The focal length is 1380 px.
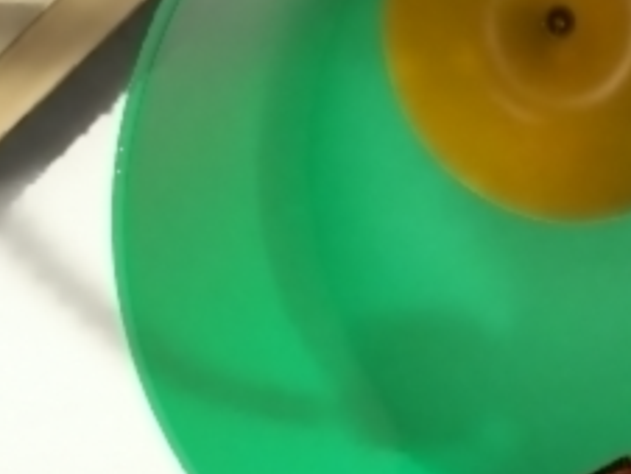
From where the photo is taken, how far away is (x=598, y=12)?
19.5cm

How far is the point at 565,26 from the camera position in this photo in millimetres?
198

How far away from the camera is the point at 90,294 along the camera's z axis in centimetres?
28.6

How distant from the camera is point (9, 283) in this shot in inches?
11.29

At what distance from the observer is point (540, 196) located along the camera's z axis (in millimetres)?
209

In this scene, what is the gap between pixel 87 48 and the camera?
21.0 cm

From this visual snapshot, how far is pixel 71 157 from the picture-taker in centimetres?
27.5

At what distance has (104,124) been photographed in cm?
27.2

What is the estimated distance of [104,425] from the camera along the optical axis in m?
0.298
